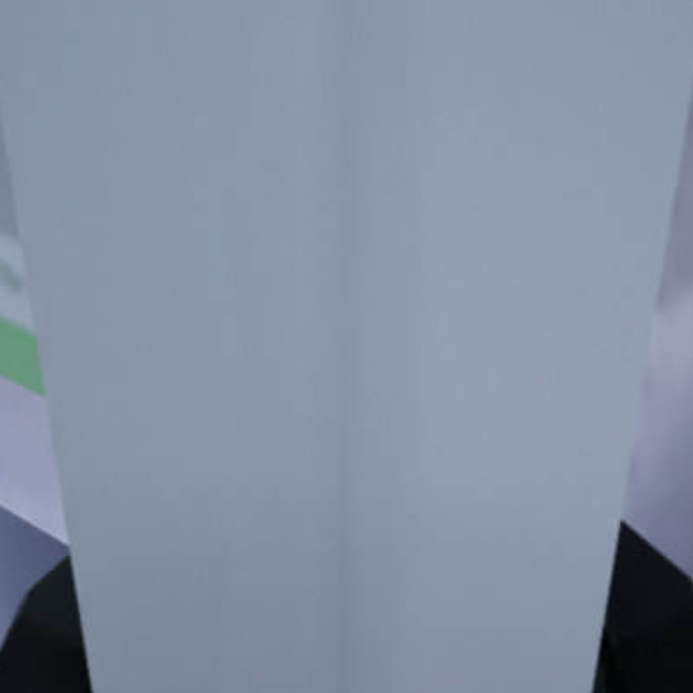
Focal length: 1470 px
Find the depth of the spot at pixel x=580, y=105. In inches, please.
roughly 2.8 inches
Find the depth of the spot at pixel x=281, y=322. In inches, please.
roughly 3.3 inches
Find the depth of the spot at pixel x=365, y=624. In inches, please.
roughly 3.9 inches
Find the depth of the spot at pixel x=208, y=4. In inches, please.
roughly 2.8 inches
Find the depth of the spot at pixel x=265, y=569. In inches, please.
roughly 3.7 inches
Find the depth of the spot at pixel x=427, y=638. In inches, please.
roughly 3.9 inches
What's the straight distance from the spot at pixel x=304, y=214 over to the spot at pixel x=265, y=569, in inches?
roughly 1.1 inches
